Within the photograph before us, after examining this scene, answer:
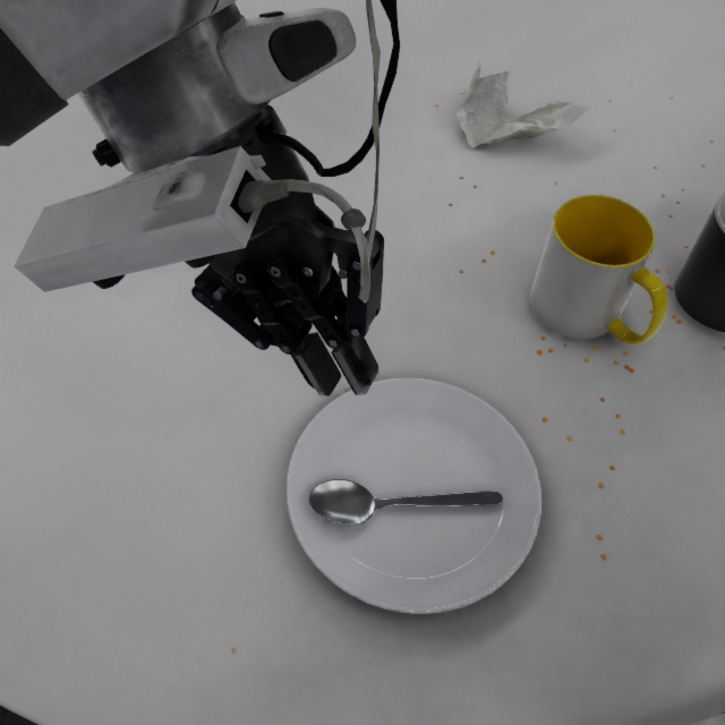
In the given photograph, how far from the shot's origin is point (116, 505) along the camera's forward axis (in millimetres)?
558

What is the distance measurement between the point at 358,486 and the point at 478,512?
0.09 meters

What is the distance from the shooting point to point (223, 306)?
450mm

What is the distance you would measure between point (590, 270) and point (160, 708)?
44.2 centimetres

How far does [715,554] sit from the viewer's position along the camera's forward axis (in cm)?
54.6

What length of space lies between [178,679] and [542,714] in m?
0.24

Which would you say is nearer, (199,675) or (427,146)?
(199,675)

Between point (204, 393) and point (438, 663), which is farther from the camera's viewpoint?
point (204, 393)

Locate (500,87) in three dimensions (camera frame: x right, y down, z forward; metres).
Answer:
(0.150, -0.300, 0.809)

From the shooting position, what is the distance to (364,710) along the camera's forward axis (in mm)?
481

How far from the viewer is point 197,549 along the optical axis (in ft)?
1.77

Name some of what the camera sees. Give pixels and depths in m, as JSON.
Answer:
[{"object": "silver spoon", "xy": [346, 509], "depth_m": 0.549}, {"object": "white plate", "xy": [435, 434], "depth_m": 0.594}, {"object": "white mug", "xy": [603, 265], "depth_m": 0.578}]

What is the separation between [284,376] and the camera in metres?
0.63

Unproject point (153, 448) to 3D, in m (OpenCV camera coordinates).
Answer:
(-0.165, 0.068, 0.587)

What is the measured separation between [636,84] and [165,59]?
0.72 metres

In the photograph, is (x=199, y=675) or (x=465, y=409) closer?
(x=199, y=675)

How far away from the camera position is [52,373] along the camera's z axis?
2.051ft

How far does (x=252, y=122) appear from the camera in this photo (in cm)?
36.6
